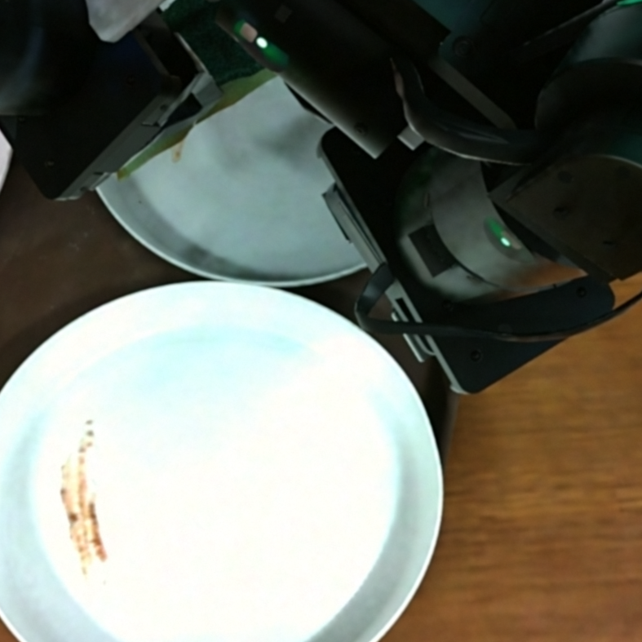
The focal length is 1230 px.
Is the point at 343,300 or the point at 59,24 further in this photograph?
the point at 343,300

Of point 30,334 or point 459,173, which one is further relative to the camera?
point 30,334

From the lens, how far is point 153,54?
0.417 m

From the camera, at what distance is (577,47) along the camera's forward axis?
256 millimetres

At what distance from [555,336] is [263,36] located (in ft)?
0.412

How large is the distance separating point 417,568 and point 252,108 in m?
0.237

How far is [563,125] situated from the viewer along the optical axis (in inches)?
10.47

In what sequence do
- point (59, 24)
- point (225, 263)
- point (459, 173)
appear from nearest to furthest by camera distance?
point (459, 173) → point (59, 24) → point (225, 263)

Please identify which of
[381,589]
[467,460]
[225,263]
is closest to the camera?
[381,589]

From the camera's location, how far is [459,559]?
498 millimetres

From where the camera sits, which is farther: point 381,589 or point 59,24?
point 381,589

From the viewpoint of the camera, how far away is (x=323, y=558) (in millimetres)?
482

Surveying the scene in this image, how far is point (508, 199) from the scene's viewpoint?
0.887 ft

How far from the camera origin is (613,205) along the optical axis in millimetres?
252

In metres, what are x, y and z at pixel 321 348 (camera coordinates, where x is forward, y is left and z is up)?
(0.532, 0.000, -0.012)

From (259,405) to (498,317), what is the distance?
13.8cm

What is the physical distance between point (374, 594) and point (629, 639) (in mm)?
103

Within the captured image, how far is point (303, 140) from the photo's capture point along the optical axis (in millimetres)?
575

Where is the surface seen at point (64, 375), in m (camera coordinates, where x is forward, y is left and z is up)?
(0.521, 0.109, -0.023)

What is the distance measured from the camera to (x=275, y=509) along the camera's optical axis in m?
0.493

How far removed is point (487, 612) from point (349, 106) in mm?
247

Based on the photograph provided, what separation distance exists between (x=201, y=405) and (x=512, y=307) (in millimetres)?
158

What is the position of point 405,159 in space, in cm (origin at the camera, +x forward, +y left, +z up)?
(41.6, -2.8, 5.5)
